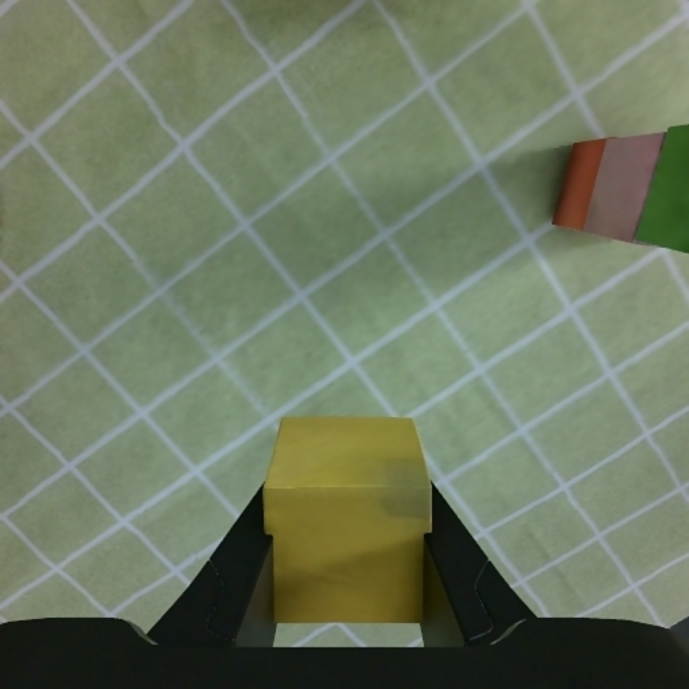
<question>I want to know how far the yellow block at (376, 494) is from the camera.
[A] 10.8 cm
[B] 6.8 cm</question>
<answer>[A]</answer>
<question>Compute the depth of pixel (536, 567) in camera coordinates.
[A] 28.9 cm
[B] 113.0 cm
[C] 57.1 cm</question>
<answer>[A]</answer>
<question>Report the depth value at the pink block at (639, 167).
[A] 4.4 cm
[B] 17.0 cm
[C] 10.8 cm
[D] 6.9 cm</question>
<answer>[B]</answer>
<question>What depth would a depth sensor at the camera report for pixel (189, 160)?
[A] 39.6 cm
[B] 22.2 cm</question>
<answer>[B]</answer>
<question>Would the red block at (572, 211) be farther from the viewpoint than pixel (592, 447)?
[A] No
[B] Yes</question>
<answer>[A]</answer>
<question>Say whether pixel (240, 8) is located less than 30 cm from the camera that shot this.
[A] Yes
[B] No</question>
<answer>[A]</answer>
